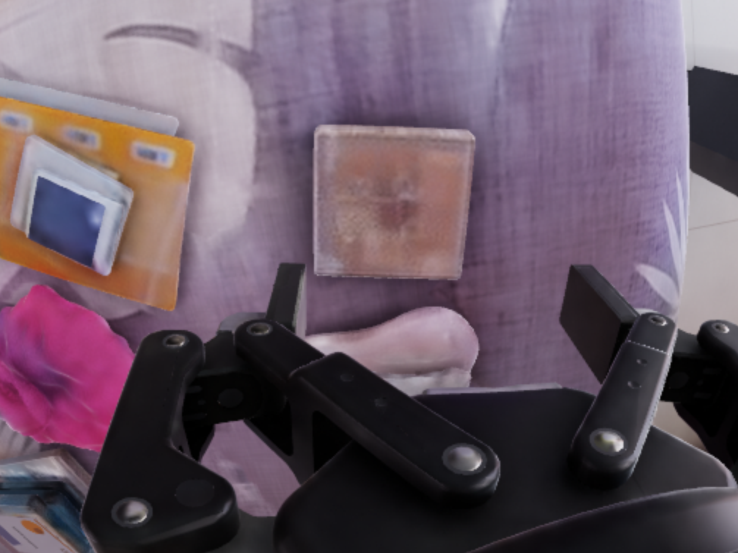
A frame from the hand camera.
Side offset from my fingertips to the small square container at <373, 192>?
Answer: left 0.018 meters
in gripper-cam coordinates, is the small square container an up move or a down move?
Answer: up
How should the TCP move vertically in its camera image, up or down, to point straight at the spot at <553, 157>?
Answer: up
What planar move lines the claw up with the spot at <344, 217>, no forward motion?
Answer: left 0.031 meters; up 0.001 meters
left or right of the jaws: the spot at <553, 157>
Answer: right
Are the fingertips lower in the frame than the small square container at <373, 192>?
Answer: yep
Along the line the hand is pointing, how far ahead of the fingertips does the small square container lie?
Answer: 0.055 meters
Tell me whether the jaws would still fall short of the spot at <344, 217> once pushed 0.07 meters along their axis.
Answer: nope
